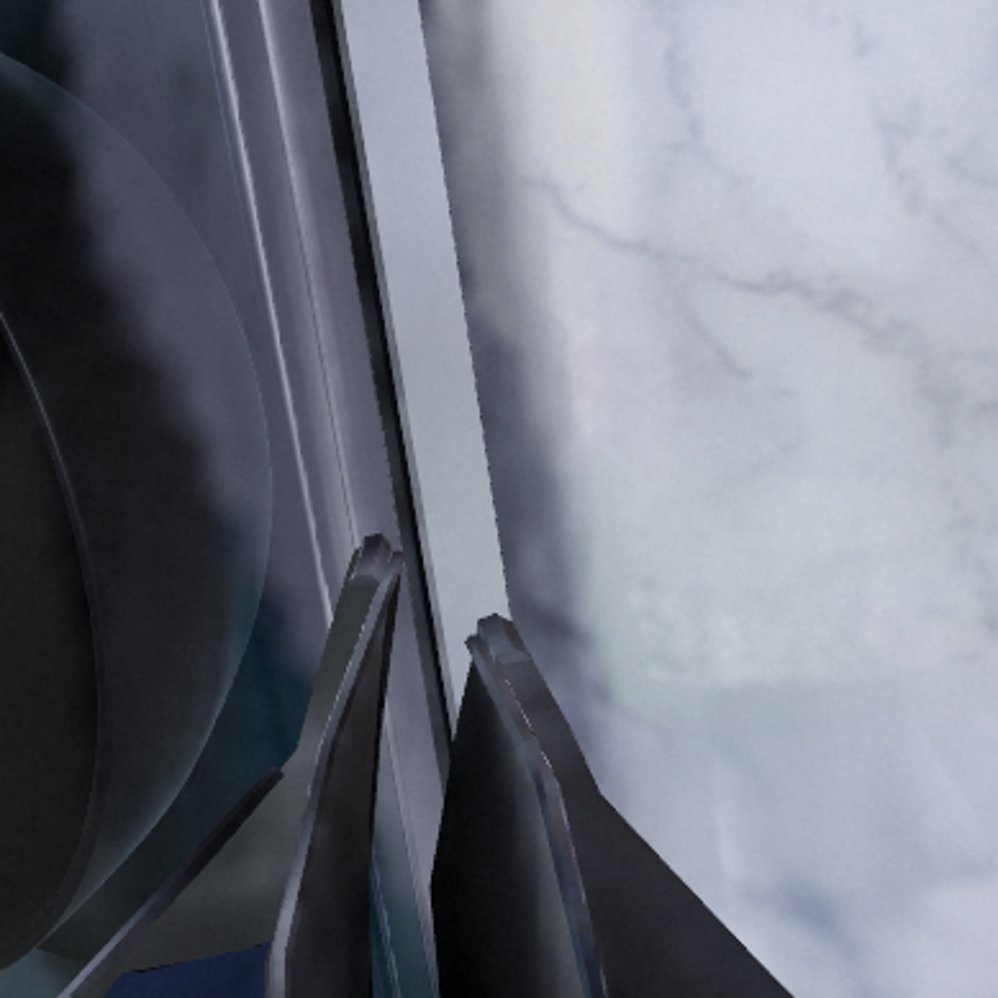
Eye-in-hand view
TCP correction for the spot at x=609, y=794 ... 2 in to the right, 5 in down
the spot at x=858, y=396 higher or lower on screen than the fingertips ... higher
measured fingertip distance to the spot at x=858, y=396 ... 7 in
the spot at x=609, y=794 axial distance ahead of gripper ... 8 in
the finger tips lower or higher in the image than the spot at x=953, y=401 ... lower
